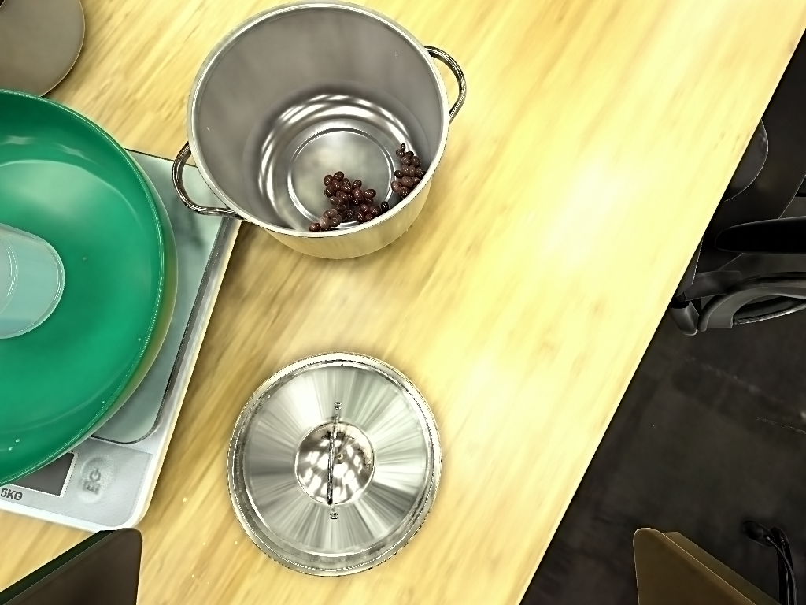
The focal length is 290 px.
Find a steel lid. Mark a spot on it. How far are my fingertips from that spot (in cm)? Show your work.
Where the fingertips would meet: pixel (391, 545), depth ≈ 6.0 cm
Steel lid: pixel (382, 492), depth ≈ 16.2 cm
Ahead = object depth − fingertip depth = 16.2 − 6.0 = 10.2 cm
Right of the fingertips ≈ -0.9 cm
Down from the fingertips ≈ 5.7 cm
Straight-line distance = √(ahead² + right² + down²) = √(10.2² + (-0.9)² + 5.7²) = 11.7 cm
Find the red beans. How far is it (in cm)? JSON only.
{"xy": [400, 154], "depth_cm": 17.9}
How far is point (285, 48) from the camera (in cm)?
15.5
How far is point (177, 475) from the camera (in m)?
0.166
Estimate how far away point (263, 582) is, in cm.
16.1
